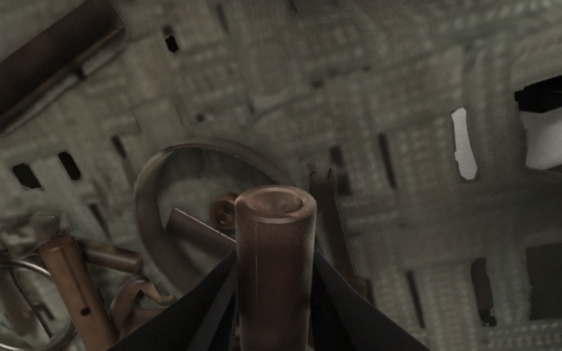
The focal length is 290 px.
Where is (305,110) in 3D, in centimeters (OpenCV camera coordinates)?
(1.6, -4.2, 18.6)

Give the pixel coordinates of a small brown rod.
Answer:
(106,252)

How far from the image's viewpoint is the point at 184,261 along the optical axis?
0.22 m

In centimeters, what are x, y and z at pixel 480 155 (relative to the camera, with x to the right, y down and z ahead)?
(12.6, -1.3, 18.3)

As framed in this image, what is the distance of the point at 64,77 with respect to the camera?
0.617 ft

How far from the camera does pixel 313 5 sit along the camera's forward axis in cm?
17.7

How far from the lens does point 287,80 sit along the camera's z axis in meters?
0.18

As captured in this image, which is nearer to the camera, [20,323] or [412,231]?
[412,231]

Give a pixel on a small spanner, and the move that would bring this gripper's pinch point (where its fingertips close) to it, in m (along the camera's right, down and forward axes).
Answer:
[328, 187], offset (0.035, -0.025, 0.087)

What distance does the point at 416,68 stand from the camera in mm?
169

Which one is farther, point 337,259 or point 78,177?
point 78,177

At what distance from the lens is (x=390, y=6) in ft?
0.57

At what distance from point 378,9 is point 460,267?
18.7 centimetres

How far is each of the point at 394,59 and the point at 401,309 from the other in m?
0.19

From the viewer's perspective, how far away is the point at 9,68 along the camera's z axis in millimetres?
172

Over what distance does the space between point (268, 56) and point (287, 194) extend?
11.0 centimetres

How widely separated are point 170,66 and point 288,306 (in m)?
0.16

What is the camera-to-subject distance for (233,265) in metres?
0.09
